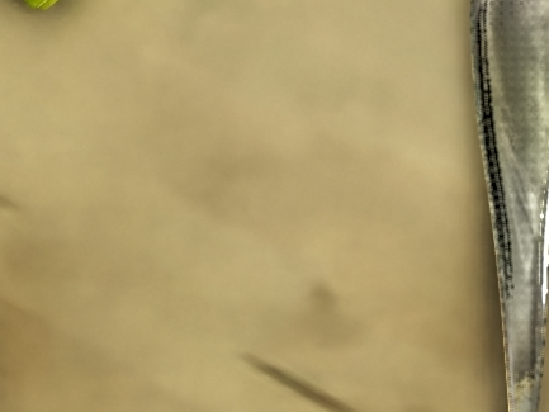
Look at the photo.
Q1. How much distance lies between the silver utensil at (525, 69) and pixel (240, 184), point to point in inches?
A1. Roughly 2.7 inches.

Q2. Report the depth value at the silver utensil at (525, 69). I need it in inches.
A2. Maybe 7.8 inches.

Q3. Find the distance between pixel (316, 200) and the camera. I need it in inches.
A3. Somewhere near 8.4 inches.

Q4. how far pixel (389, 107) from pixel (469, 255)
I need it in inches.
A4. 1.6 inches

